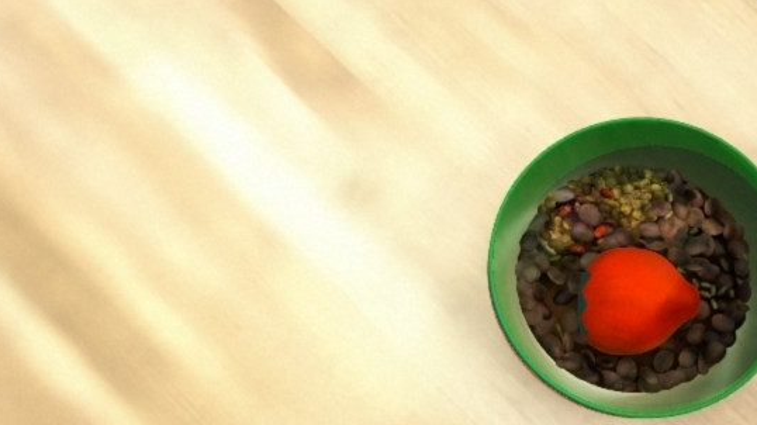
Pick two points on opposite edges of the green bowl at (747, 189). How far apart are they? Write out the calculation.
True size ≈ 12.0 cm
Edges: (643, 117), (643, 417)
Size in the image = 417 - 117 = 300 px
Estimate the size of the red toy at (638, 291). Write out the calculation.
True size ≈ 4.6 cm
Edges: (588, 343), (669, 261)
Size in the image = sqrt((669 - 588)^2 + (343 - 261)^2) = 115 px
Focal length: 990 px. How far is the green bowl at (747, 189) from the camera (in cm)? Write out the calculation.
Distance from the camera = focal length * true size / size in the image = 990 * 12.0 / 300 = 39.6 cm
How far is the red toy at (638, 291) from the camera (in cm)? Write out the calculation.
Distance from the camera = focal length * true size / size in the image = 990 * 4.6 / 115 = 39.6 cm
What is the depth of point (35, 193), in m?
0.48
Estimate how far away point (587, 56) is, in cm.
47.2
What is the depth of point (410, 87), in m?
0.47
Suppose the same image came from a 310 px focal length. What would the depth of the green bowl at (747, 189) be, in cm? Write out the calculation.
Distance from the camera = focal length * true size / size in the image = 310 * 12.0 / 300 = 12.4 cm
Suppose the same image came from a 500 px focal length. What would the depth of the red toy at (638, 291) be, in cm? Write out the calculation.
Distance from the camera = focal length * true size / size in the image = 500 * 4.6 / 115 = 20.0 cm
